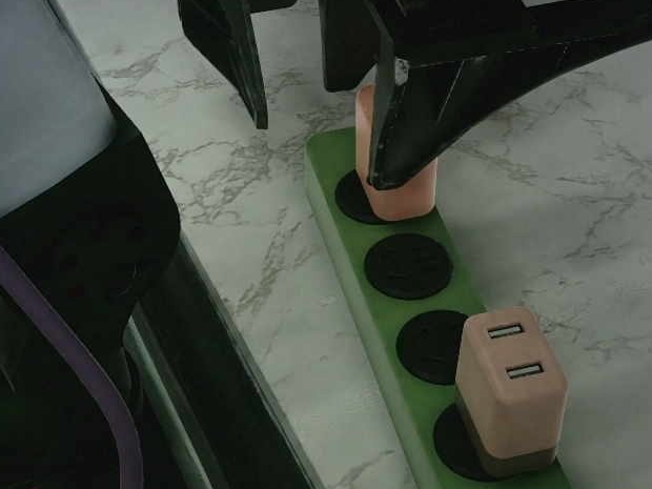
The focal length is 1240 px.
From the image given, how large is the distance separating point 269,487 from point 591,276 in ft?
0.57

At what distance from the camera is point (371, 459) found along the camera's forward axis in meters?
0.48

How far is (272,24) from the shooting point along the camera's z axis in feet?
2.24

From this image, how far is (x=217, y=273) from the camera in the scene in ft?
1.81

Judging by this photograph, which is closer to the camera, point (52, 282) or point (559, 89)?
point (52, 282)

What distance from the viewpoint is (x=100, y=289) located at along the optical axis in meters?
0.40

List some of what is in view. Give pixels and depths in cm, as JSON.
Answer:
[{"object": "pink dual usb charger", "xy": [505, 382], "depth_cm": 41.0}]

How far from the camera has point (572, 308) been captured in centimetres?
53.5

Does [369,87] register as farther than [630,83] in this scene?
No

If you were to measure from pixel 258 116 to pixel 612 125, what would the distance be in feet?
0.60

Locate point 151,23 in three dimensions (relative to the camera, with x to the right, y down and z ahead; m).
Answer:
(-0.096, -0.122, 0.686)

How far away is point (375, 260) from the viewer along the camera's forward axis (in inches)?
20.19

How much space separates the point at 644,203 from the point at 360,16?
16.9 centimetres

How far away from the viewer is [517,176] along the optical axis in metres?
0.59

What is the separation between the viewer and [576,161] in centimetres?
60.1

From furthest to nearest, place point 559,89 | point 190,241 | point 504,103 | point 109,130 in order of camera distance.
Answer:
1. point 559,89
2. point 190,241
3. point 504,103
4. point 109,130

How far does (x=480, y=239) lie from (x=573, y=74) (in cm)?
13.4

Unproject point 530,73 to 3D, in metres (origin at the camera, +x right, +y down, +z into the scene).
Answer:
(0.075, -0.063, 0.454)
